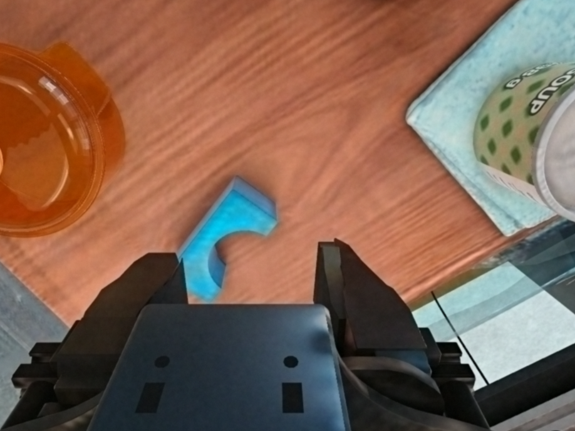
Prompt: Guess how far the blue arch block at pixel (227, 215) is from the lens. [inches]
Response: 7.9 inches.

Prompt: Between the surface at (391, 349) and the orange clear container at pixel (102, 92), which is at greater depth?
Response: The orange clear container at pixel (102, 92).

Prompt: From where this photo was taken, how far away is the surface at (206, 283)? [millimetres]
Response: 213 millimetres.

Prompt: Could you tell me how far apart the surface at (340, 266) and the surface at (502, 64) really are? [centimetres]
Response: 16.0 centimetres.

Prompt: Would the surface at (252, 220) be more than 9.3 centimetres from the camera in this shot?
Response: Yes.

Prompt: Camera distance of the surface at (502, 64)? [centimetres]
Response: 20.2 centimetres.

